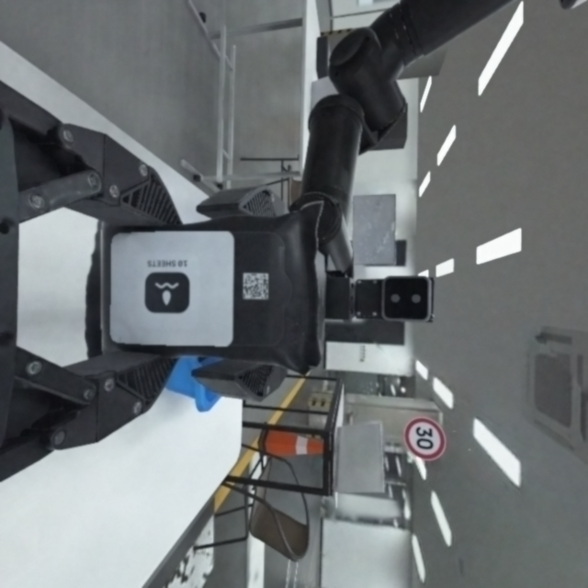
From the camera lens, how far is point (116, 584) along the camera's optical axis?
39.1cm

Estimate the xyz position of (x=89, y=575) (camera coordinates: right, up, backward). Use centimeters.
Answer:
(-22.7, -31.3, -35.1)

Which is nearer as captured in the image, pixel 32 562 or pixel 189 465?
pixel 32 562

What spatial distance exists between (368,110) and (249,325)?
454mm

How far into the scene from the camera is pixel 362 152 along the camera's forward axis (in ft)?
1.678

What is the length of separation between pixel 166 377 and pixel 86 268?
24.5 cm

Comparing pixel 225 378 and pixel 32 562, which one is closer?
pixel 225 378

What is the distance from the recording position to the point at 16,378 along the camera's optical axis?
84 mm

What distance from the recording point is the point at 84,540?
0.343 meters

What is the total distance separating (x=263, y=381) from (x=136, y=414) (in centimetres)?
7.6

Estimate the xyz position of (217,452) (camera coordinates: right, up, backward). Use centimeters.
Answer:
(-16.3, -33.7, -67.2)

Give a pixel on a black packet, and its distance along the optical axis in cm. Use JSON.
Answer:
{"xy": [176, 300], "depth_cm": 15.0}

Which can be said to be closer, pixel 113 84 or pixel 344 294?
pixel 344 294

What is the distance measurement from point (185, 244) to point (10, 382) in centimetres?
9.3

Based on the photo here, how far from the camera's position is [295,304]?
0.153m

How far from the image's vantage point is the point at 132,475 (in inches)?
16.40

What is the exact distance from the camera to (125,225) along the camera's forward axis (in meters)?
0.159

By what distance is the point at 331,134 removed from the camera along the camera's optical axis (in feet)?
1.397
